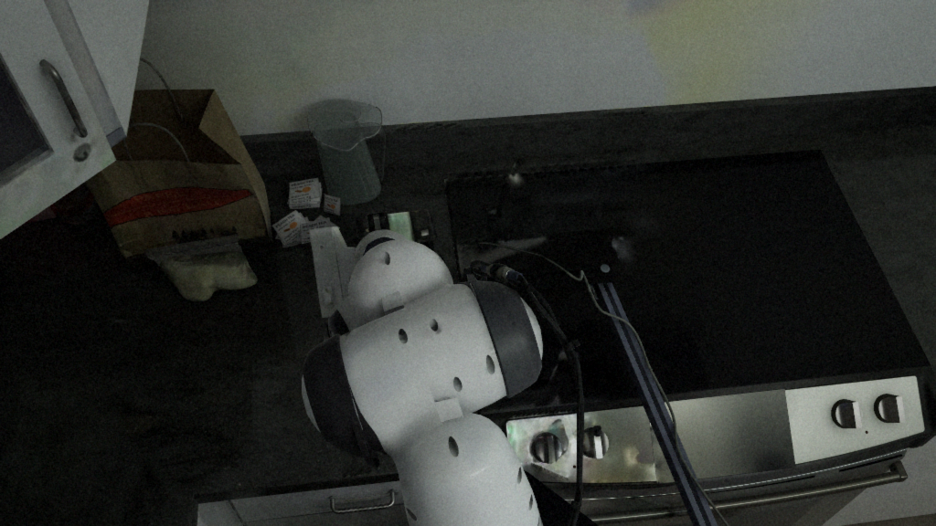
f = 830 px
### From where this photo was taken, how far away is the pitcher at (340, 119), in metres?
1.48 m.

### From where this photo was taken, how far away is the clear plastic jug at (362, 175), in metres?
1.53 m.

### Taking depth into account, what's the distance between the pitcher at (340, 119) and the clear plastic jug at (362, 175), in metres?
0.11 m.

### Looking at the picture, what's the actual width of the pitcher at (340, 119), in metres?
0.13 m.

